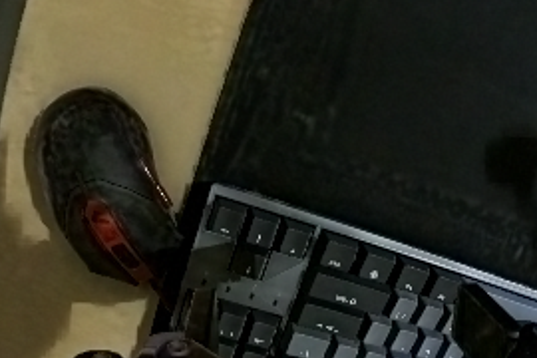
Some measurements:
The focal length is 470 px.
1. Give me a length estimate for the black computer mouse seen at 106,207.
119 millimetres.
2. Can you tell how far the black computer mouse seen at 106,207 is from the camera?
242 millimetres.
